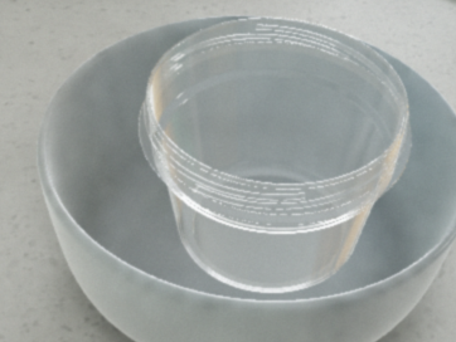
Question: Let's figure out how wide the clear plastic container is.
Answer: 4.2 inches

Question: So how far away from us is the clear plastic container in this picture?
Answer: 18.2 inches

